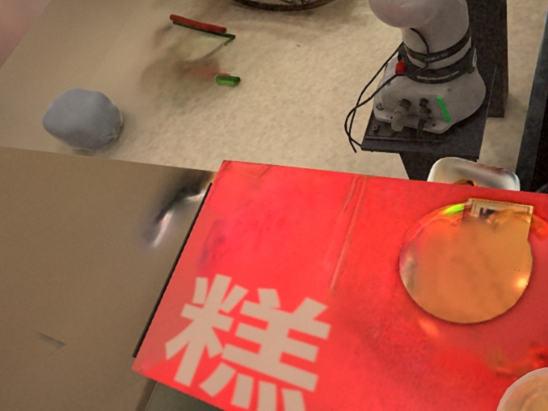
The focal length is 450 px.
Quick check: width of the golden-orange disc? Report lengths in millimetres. about 160mm
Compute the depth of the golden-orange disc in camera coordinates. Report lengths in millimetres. about 552mm
